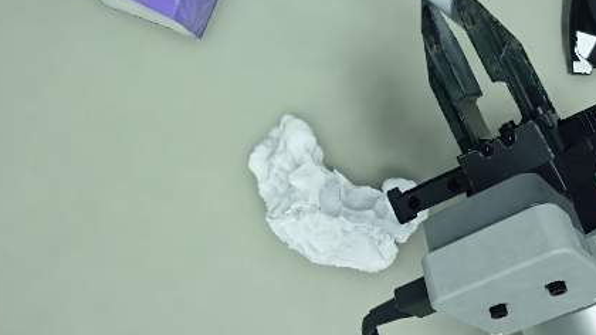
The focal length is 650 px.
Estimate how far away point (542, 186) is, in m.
0.196
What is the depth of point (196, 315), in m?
0.474
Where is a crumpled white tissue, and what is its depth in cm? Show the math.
Pixel: (294, 183)
Edge pixels: (249, 159), (400, 242)
Apparent size = √((400 − 249)² + (242 − 159)²) = 172 px
Real size ≈ 12.5 cm
Depth = focal length × real size ÷ apparent size = 650 × 12.5 ÷ 172 = 47.2 cm
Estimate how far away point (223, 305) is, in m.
0.474
